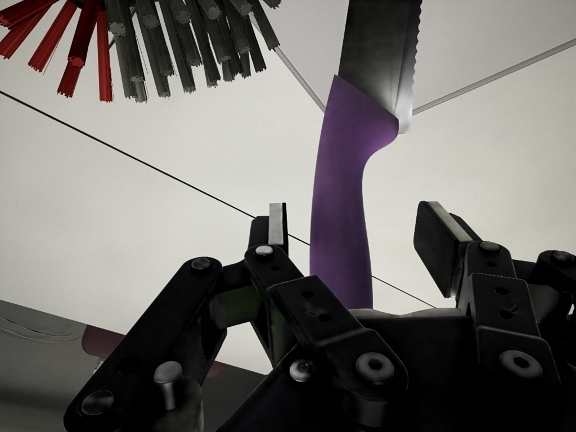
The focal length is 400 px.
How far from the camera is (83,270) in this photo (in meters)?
0.767

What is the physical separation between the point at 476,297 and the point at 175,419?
70mm

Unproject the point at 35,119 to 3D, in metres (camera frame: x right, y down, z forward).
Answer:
(-0.276, -0.105, 0.438)

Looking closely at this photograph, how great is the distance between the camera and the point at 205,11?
10.7 centimetres

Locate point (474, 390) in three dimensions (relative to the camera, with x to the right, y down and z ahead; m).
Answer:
(0.035, 0.033, 0.075)

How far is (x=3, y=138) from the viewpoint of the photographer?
0.469 metres

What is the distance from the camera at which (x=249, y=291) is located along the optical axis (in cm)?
11.6

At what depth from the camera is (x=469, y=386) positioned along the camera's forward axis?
0.076 m

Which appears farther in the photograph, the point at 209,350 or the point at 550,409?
the point at 209,350

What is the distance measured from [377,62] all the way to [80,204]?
0.522m

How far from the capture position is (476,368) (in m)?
0.074

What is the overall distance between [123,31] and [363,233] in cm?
11.4

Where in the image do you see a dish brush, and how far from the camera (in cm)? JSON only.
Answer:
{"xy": [115, 13], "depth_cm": 10.1}

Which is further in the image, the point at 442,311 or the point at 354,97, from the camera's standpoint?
the point at 354,97

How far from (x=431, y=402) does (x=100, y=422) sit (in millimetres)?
58

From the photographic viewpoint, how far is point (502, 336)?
7.6 centimetres

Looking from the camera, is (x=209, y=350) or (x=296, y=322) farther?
(x=209, y=350)

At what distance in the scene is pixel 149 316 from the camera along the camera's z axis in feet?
0.307
